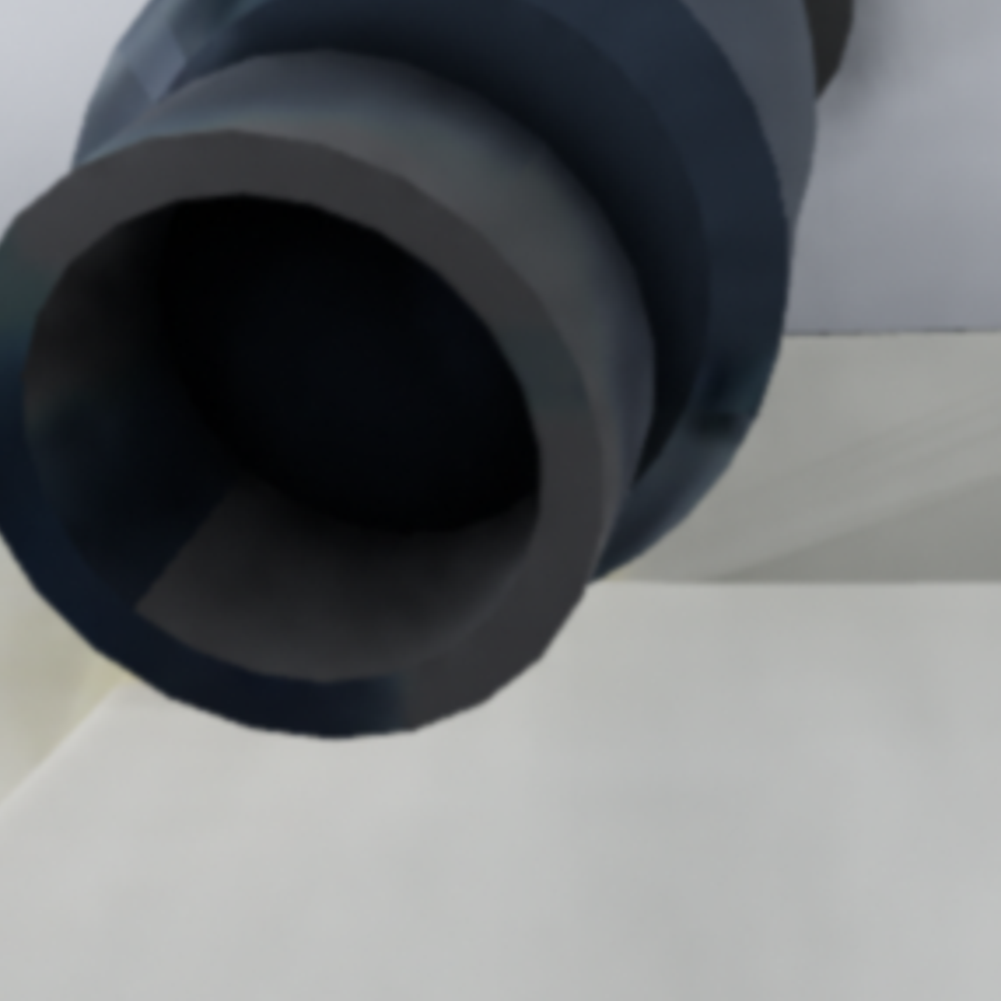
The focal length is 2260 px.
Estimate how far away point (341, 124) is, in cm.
9.5
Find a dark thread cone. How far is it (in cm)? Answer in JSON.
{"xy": [390, 117], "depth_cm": 9.9}
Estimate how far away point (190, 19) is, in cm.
11.1
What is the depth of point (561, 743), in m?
0.24
